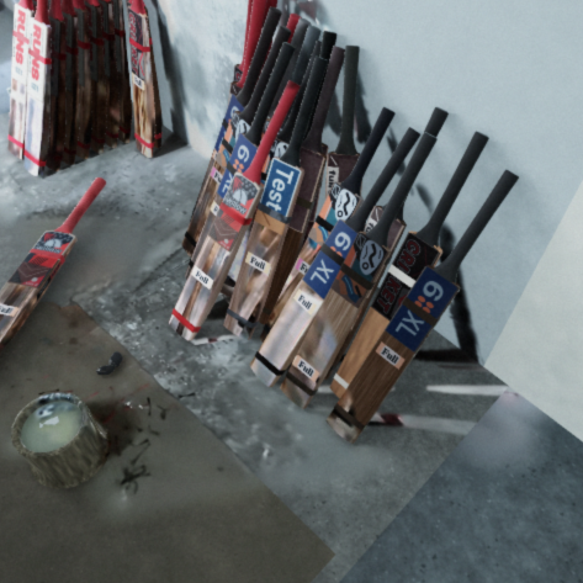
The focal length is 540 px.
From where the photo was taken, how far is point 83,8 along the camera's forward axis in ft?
6.652

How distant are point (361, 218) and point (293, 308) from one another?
33.9 cm

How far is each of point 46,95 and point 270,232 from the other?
44.21 inches

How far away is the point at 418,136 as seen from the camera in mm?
1375

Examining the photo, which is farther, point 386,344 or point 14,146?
point 14,146

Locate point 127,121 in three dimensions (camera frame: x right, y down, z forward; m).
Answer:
(-0.691, -0.723, 2.365)

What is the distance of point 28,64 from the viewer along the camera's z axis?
2.096 metres

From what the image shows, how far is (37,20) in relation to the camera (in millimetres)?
1989

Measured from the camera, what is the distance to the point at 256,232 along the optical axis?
164.4cm

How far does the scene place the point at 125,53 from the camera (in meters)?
2.186

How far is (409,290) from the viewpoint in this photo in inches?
55.58

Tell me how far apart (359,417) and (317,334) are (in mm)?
262

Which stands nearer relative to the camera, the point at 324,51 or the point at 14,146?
the point at 324,51

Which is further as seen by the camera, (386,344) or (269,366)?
(269,366)

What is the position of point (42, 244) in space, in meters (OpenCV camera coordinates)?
(-0.861, -0.163, 1.965)

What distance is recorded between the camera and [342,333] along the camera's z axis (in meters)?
1.489

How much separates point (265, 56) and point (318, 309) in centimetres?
76.0
